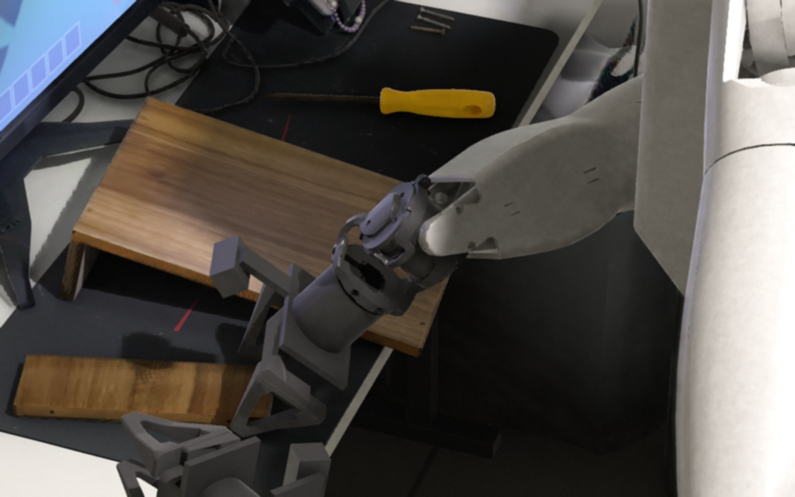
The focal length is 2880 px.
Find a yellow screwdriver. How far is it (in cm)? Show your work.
Position in the image: (458, 103)
Endpoints: (280, 99), (495, 104)
Apparent size = sqrt((495 - 280)^2 + (104 - 99)^2) = 215 px
Physical size ≈ 20.1 cm
Depth = focal length * physical size / apparent size = 2880 * 20.1 / 215 = 269.2 cm
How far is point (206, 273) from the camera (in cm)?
240.5
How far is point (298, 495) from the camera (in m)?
2.052
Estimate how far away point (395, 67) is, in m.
2.748
